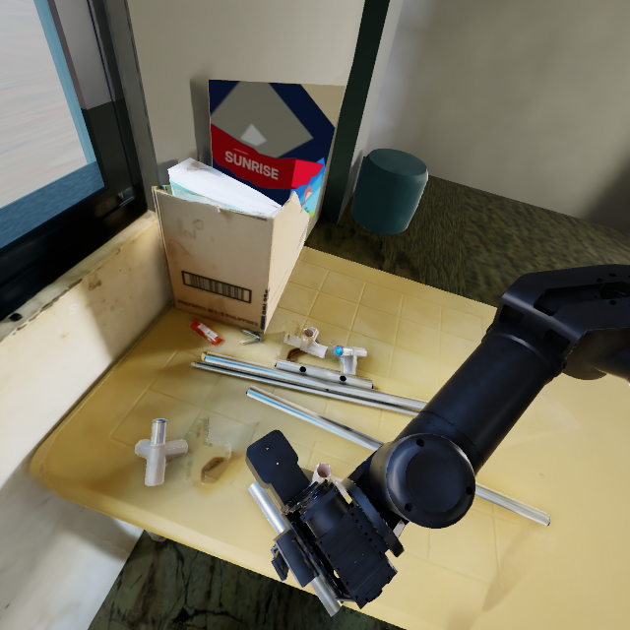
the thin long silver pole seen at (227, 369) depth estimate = 69.0 centimeters
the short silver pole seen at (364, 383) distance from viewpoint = 70.5 centimeters
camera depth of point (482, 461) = 32.5 centimeters
